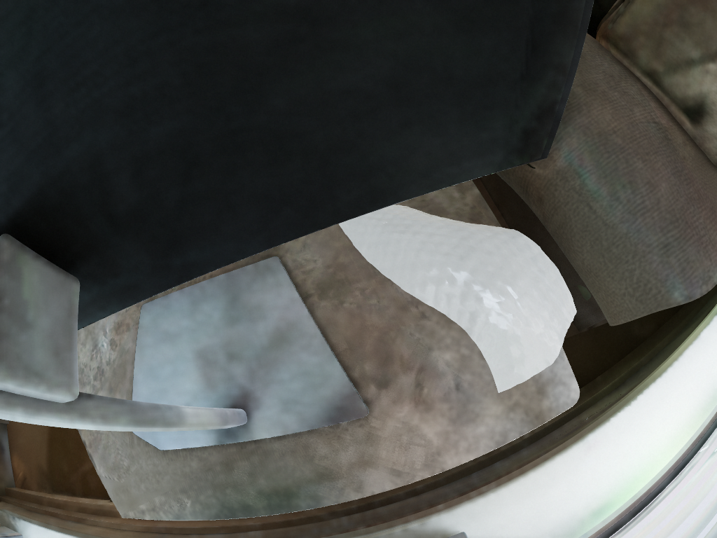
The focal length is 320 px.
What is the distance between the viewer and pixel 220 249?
0.424ft

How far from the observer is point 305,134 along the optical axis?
9.8 centimetres

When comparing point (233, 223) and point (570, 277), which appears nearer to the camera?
point (233, 223)

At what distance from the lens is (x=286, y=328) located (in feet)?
0.870

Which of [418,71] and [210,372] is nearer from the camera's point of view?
[418,71]

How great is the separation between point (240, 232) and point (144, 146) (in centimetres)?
5.6

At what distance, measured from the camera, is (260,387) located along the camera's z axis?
0.806 ft

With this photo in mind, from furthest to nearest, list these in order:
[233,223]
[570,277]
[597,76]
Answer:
1. [570,277]
2. [597,76]
3. [233,223]

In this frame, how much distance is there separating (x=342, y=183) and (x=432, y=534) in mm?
309

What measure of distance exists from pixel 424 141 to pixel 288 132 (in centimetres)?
5.4

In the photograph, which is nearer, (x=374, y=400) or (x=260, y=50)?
(x=260, y=50)

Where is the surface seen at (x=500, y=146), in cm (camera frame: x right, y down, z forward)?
(6.7, -5.8, 13.1)

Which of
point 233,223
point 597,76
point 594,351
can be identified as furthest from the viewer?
point 594,351

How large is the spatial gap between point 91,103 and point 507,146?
168 millimetres

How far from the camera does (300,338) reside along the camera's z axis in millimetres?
261

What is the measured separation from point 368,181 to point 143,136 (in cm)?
8.7

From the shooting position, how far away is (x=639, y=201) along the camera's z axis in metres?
0.162

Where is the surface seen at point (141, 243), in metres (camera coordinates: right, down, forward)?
(-0.089, -0.010, 0.108)

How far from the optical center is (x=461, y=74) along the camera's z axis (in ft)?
0.306

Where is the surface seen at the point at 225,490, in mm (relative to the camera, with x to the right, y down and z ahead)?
(-116, 193, 211)

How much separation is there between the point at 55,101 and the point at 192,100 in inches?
1.73

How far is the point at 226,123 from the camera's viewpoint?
8.4 centimetres

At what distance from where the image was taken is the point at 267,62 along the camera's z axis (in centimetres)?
7.2
